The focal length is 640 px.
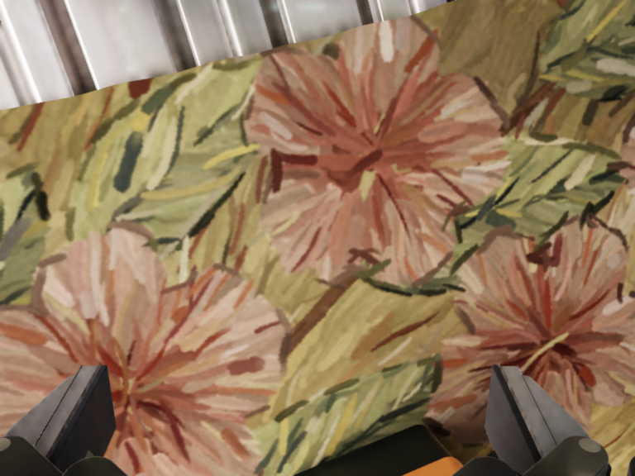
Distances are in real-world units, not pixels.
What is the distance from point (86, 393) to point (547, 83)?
23.9 cm

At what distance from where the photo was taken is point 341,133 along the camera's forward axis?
0.27 meters

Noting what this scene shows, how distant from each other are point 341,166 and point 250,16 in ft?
0.23

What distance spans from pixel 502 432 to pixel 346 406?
15.2cm

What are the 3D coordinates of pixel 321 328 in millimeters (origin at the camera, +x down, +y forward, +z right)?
(41, 285, 2)

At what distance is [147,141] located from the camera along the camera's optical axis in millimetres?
251

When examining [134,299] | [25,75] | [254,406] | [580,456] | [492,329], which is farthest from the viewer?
[492,329]

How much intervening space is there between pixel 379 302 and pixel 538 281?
0.270 ft

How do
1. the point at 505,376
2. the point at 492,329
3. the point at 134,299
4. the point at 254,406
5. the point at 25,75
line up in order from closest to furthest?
the point at 505,376
the point at 25,75
the point at 134,299
the point at 254,406
the point at 492,329

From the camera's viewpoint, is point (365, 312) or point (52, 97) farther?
point (365, 312)

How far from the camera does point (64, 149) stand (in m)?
0.24

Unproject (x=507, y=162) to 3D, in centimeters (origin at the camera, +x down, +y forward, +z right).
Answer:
(-3.5, 29.3, 8.8)

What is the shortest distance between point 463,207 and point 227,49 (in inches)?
4.94

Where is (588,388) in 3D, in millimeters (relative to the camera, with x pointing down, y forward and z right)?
(78, 330, 141)

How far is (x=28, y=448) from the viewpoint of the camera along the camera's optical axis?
12.4cm

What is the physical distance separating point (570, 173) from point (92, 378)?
9.43 inches

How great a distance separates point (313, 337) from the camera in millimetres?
285

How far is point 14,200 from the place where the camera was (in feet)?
0.80

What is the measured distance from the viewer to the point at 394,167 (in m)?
0.28

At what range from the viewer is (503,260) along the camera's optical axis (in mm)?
303

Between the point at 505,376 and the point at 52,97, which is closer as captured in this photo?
the point at 505,376

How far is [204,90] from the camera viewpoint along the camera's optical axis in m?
0.25

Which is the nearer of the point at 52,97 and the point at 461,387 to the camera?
the point at 52,97
